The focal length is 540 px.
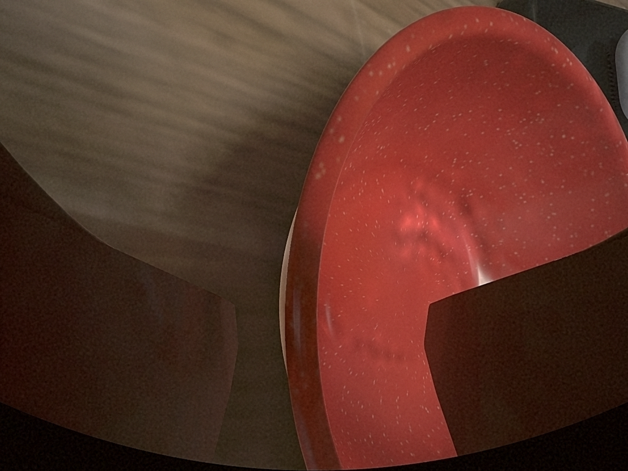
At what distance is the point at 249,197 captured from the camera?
0.525 ft

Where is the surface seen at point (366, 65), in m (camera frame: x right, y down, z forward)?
(0.011, -0.037, 0.115)

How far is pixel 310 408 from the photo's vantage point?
101 mm

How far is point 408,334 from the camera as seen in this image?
0.190 metres

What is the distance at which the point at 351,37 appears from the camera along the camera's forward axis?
7.39 inches

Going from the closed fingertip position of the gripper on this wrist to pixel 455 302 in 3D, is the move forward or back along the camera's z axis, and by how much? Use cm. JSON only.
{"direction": "back", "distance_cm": 2.3}

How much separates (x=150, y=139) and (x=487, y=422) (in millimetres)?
108

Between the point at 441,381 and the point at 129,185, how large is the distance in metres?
0.091

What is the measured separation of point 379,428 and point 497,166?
0.338 feet

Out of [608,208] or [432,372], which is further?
[608,208]

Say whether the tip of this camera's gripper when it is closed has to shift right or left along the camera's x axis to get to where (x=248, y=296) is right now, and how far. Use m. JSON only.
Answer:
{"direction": "left", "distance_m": 0.023}

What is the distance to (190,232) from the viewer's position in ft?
0.486

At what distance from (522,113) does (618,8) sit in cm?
14.3

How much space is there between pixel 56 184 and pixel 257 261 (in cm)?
5.9

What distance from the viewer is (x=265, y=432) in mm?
159

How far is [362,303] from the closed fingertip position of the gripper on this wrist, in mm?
65

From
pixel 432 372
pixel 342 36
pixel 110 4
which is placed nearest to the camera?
pixel 432 372

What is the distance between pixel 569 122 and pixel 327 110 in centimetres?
8.3

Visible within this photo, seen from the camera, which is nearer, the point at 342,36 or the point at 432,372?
the point at 432,372

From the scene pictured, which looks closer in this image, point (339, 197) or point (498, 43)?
point (498, 43)

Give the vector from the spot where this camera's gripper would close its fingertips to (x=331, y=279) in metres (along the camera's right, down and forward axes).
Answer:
(0.002, -0.005, 0.056)

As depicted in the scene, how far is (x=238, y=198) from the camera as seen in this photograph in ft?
0.518

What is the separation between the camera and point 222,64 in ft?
0.515

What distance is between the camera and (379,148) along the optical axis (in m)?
0.176

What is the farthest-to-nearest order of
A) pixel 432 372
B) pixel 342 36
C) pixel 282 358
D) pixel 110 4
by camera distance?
pixel 342 36 → pixel 282 358 → pixel 110 4 → pixel 432 372

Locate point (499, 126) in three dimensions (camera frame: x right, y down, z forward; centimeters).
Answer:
(6.5, -3.8, 18.7)

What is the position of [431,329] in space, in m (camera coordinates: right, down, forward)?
(0.024, 0.019, 0.110)
